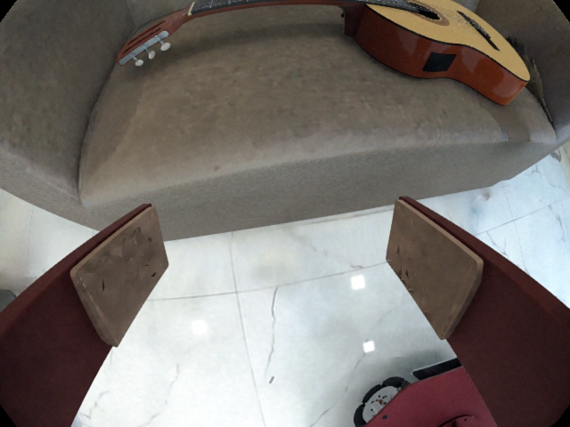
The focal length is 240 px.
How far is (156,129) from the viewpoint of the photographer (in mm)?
366

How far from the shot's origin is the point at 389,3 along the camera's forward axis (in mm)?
297

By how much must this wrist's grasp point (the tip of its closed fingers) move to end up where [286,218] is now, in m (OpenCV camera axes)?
(0.007, 0.007, 0.584)

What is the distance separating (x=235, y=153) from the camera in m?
0.35

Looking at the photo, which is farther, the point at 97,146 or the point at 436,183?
the point at 436,183

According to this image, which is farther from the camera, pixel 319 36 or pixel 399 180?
pixel 399 180

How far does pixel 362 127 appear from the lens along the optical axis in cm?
34.9

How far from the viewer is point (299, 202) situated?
54.3 cm

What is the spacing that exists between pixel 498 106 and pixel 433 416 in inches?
30.52

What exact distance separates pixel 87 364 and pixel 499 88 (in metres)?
0.67

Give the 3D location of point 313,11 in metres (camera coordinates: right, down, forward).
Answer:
(0.073, -0.512, 0.440)

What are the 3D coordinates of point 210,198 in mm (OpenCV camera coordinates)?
(-142, -28, 437)

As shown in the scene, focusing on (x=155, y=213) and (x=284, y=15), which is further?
(x=284, y=15)

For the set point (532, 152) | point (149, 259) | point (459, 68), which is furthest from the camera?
point (532, 152)

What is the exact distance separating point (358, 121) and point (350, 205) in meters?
0.32

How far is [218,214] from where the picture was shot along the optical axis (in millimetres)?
533

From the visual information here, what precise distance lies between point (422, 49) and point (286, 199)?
41.4cm

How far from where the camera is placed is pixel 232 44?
40.7 centimetres

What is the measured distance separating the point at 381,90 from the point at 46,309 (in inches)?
18.57

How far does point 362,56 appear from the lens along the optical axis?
0.39 meters

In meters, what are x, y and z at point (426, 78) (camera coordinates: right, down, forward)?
(0.285, -0.273, 0.364)

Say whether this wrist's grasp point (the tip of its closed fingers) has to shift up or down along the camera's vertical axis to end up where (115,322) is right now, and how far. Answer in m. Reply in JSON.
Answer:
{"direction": "down", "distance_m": 0.018}

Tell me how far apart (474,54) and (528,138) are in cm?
29.0

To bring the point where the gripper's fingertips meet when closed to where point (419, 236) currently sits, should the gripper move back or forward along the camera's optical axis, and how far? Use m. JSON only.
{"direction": "back", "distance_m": 0.017}

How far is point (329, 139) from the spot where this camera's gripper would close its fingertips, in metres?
0.31

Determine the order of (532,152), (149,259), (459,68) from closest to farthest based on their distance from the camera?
(149,259)
(459,68)
(532,152)

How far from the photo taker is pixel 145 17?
1.547ft
